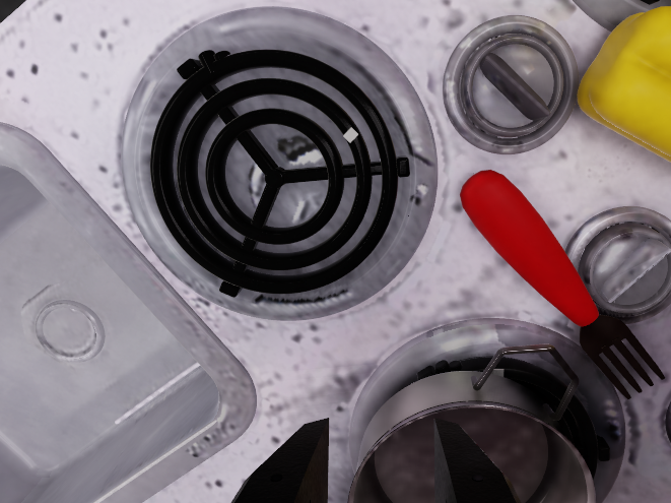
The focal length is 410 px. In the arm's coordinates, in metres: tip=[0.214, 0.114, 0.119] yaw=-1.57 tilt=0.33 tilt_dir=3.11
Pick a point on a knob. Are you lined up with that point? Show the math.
Knob: pixel (502, 86)
Where the gripper would land: (386, 340)
Error right in the image ≈ 0.047 m
Error up in the image ≈ 0.116 m
Image right, in the arm's axes = (cos(yaw), sin(yaw)) = (cos(-1.57), sin(-1.57)) = (0.001, -1.000)
Image up, in the arm's axes = (-sin(yaw), cos(yaw)) = (1.000, 0.001)
Move = error right * image right + error up * image up = 0.047 * (0.001, -1.000) + 0.116 * (1.000, 0.001) = (0.116, -0.047) m
Target = tip + move = (0.214, 0.114) + (0.116, -0.047) = (0.330, 0.067) m
Length of the move = sqrt(0.116^2 + (-0.047)^2) = 0.125 m
Lined up (within 0.02 m)? 0.125 >= 0.02, so no
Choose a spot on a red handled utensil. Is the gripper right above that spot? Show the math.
Red handled utensil: pixel (560, 284)
Where the gripper would land: (386, 340)
Error right in the image ≈ 0.074 m
Error up in the image ≈ 0.035 m
Image right, in the arm's axes = (cos(yaw), sin(yaw)) = (cos(-1.57), sin(-1.57)) = (0.001, -1.000)
Image up, in the arm's axes = (-sin(yaw), cos(yaw)) = (1.000, 0.001)
Move = error right * image right + error up * image up = 0.074 * (0.001, -1.000) + 0.035 * (1.000, 0.001) = (0.035, -0.074) m
Target = tip + move = (0.214, 0.114) + (0.035, -0.074) = (0.249, 0.040) m
Length of the move = sqrt(0.035^2 + (-0.074)^2) = 0.082 m
Lined up (within 0.02 m)? 0.082 >= 0.02, so no
